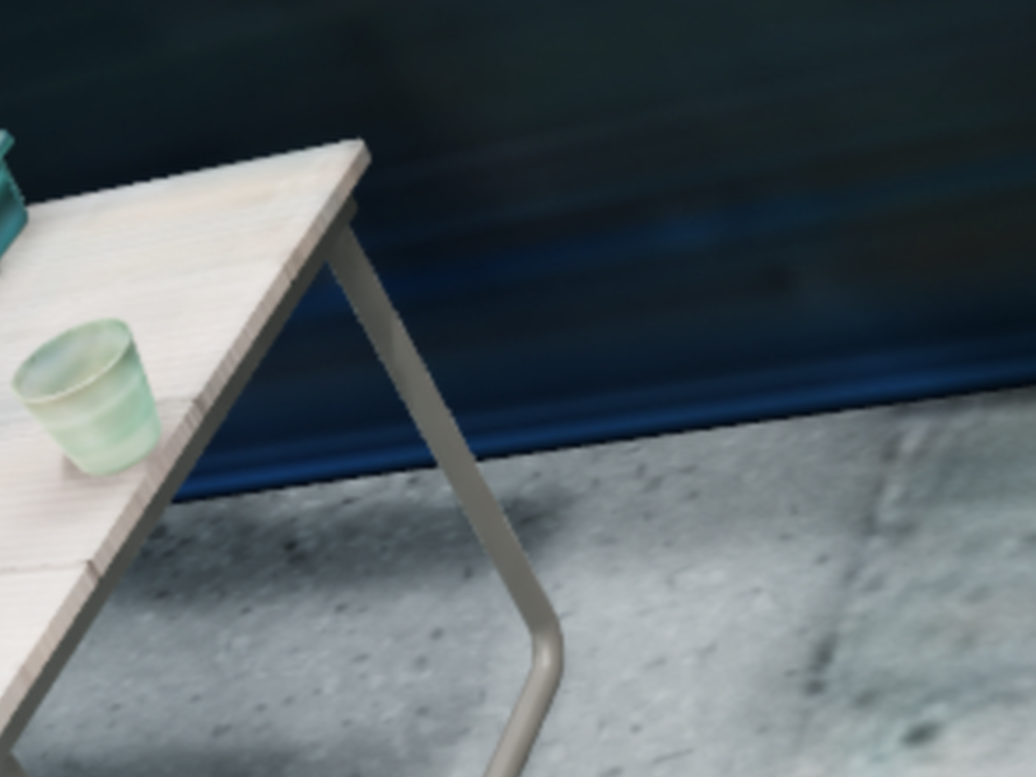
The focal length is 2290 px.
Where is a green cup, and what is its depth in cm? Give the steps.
Location: (92, 362)
Edge pixels: (35, 419), (150, 381)
Apparent size = √((150 - 35)² + (419 - 381)²) = 121 px
Physical size ≈ 7.0 cm
Distance = focal length × physical size / apparent size = 2290 × 7.0 / 121 = 132.5 cm
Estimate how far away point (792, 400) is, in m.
1.87
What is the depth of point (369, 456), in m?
2.08
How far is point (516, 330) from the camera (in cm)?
192.8
